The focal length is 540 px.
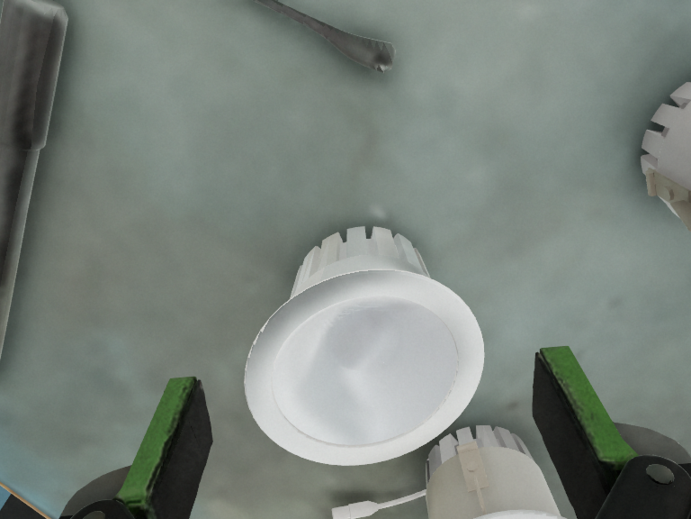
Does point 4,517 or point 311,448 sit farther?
point 4,517

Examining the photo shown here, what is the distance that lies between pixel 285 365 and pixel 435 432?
0.163 feet

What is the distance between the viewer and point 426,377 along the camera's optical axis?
0.163 metres

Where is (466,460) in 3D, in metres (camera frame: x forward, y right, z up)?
(0.215, 0.049, -0.081)

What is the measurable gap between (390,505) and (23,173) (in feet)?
0.662

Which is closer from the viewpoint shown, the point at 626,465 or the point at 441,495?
the point at 626,465

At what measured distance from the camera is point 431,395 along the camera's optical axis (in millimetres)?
162

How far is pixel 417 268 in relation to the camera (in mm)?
168

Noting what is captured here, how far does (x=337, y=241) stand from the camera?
185mm

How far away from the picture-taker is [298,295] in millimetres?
143

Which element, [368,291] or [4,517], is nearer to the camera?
[368,291]

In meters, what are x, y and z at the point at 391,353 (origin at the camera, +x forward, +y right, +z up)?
(0.170, 0.015, -0.030)

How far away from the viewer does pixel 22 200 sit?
7.04 inches

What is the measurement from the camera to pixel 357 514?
245 millimetres

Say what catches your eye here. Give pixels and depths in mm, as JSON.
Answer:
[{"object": "dark grey strip", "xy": [363, 56], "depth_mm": 159}, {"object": "white light fixture", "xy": [360, 330], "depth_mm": 164}, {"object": "led fixture", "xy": [489, 480], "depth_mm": 205}]

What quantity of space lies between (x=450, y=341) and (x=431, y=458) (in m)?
0.106

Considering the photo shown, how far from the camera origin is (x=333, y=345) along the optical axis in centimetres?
16.6

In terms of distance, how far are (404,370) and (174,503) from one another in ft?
0.252
